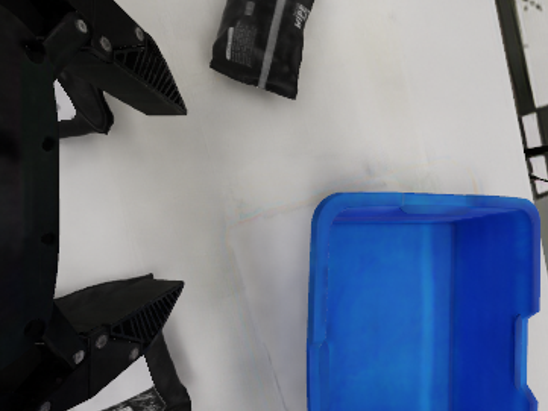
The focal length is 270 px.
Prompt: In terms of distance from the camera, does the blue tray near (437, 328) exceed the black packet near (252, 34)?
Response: yes

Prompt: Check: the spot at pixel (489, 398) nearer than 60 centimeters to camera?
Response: yes

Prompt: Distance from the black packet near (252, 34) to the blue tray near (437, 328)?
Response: 0.380 meters or so.

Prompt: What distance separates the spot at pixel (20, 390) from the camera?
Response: About 0.092 meters.

